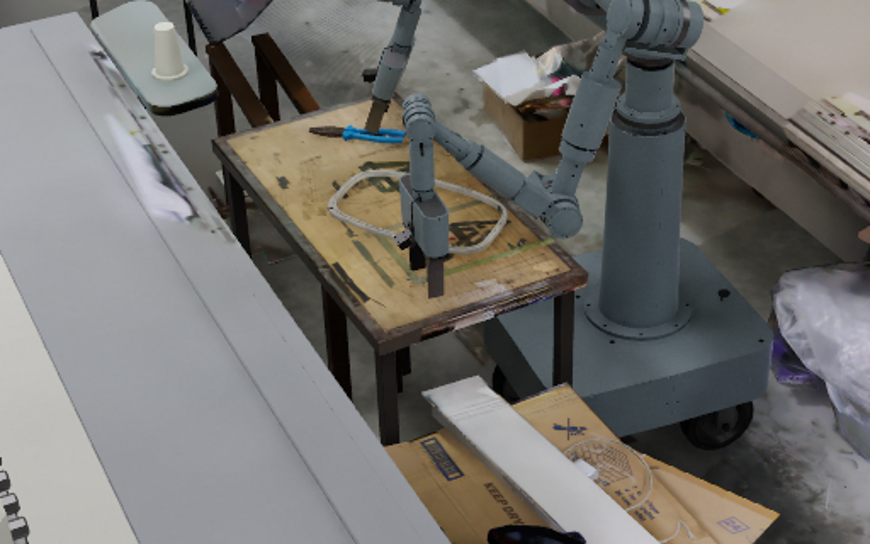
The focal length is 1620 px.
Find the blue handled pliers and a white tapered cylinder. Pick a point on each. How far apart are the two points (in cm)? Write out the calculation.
Blue handled pliers: at (355, 133), depth ~ 351.6 cm
White tapered cylinder: at (163, 55), depth ~ 367.8 cm
Difference in the image plane ~ 48.5 cm
Depth difference = 367.8 - 351.6 = 16.2 cm
Total distance = sqrt(difference in the image plane**2 + depth difference**2) = sqrt(48.5**2 + 16.2**2) = 51.1 cm
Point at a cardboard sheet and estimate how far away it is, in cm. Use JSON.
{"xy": [712, 512], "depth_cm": 289.7}
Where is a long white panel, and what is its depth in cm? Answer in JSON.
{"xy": [563, 490], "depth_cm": 289.1}
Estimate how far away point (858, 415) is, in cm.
372.7
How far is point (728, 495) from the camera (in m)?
2.938
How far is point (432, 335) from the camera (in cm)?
297.7
